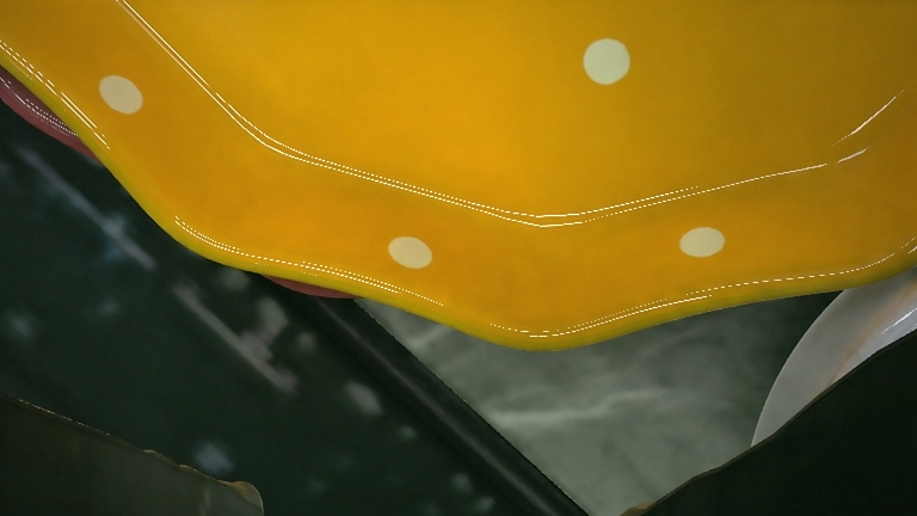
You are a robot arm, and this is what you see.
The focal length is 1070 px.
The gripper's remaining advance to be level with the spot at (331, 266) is 0.065 meters.
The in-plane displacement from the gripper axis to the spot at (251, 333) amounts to 0.035 meters to the left and 0.039 meters down.
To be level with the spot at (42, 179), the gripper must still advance 0.104 meters.
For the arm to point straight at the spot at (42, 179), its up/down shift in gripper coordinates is 0.012 meters down.
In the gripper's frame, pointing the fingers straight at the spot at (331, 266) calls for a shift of 0.016 meters to the left and 0.011 meters down.
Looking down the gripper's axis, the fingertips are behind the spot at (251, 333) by 0.098 meters.
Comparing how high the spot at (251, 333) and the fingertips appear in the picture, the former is higher.
